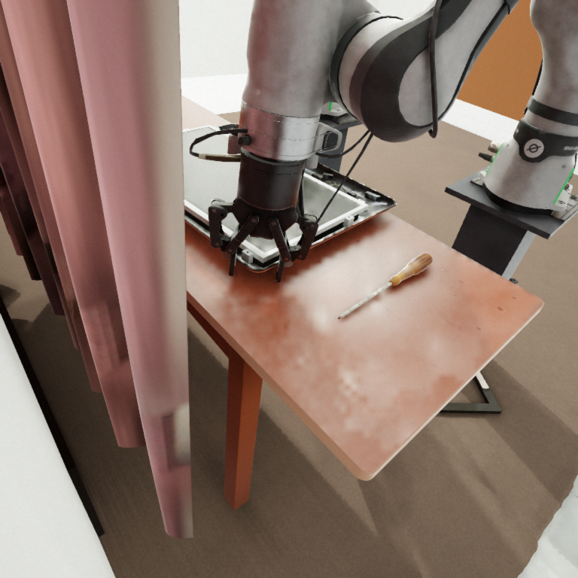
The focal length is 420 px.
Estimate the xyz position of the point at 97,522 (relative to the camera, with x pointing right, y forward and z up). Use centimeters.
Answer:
(-32.9, 71.7, -40.1)

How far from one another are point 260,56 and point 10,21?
8.06 inches

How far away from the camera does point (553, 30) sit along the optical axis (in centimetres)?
70.9

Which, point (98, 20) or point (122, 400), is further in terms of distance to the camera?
point (122, 400)

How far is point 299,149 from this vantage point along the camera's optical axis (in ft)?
1.487

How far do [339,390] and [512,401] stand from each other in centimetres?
83.6

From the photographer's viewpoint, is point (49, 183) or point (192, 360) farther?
point (192, 360)

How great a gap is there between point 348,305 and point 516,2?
1.210ft

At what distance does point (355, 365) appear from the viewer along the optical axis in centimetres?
50.1

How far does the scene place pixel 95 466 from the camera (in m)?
0.843

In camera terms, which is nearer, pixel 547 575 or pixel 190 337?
pixel 547 575

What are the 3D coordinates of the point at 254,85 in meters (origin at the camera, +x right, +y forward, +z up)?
(-0.036, 0.425, 0.207)

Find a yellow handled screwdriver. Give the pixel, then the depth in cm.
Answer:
(423, 263), 64.7 cm

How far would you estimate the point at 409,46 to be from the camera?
0.350 m

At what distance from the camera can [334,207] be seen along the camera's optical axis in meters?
0.711

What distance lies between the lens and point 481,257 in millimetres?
990

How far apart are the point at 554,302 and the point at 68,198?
1.538 m

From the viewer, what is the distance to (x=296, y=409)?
0.455m
